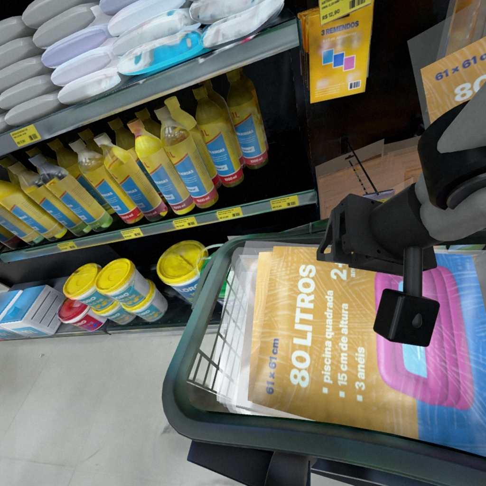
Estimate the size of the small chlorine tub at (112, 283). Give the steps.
Real span: about 25.2 cm
Edge pixels: (106, 265), (137, 304)
Span in the image = sqrt((137 - 106)^2 + (304 - 265)^2) = 50 px
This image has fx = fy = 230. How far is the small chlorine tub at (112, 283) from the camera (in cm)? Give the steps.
Depth = focal length * real span / span in the image = 230 * 25.2 / 50 = 115.9 cm
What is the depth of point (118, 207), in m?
0.745
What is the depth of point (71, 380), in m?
1.437
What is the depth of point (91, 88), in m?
0.484
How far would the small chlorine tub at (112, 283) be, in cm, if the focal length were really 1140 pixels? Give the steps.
Depth = focal length * real span / span in the image = 1140 * 25.2 / 50 = 574.6 cm
